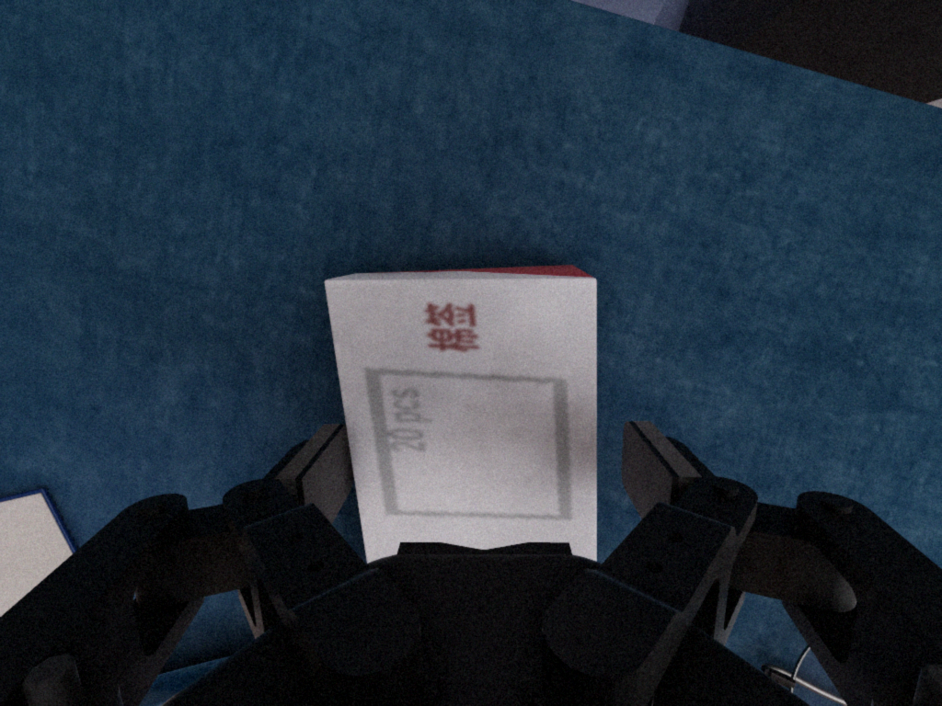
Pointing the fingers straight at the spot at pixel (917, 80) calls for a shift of 11.0in to the right and 6.6in up.
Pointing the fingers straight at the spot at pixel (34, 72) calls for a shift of 5.8in to the left and 4.6in up.
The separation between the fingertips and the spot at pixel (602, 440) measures 2.0in.
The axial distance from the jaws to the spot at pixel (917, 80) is 8.0in.
